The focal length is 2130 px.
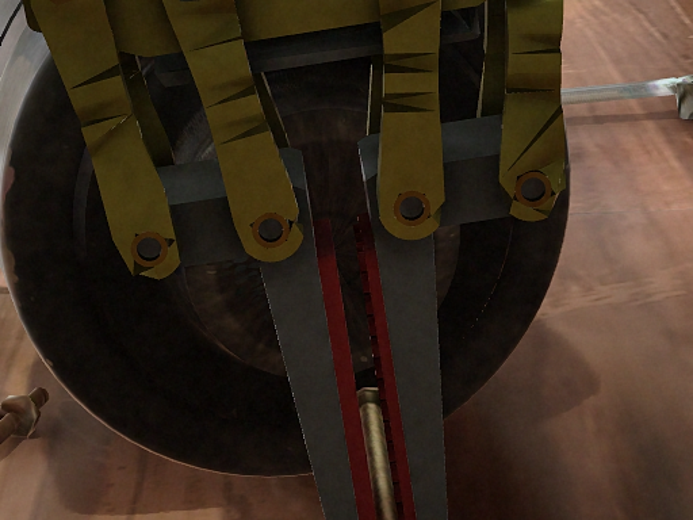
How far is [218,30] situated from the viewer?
1.093ft

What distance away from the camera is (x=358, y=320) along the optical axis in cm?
44.2

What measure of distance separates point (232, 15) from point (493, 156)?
0.05 m

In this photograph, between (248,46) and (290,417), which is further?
(290,417)

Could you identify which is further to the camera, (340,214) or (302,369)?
(340,214)

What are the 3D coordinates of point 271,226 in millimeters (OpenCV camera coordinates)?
(-12, -5, 344)

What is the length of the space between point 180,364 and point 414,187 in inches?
5.20

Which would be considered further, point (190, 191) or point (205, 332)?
point (205, 332)

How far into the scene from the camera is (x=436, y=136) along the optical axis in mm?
339

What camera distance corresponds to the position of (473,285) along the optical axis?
1.545 ft

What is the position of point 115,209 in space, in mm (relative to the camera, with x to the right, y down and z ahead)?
(-37, -8, 341)

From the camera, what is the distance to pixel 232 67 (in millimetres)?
334

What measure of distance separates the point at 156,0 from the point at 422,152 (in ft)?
0.16

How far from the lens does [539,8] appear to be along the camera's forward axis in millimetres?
334

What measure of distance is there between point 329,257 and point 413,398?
0.093 ft

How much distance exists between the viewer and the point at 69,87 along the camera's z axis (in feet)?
1.09

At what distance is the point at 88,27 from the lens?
333mm
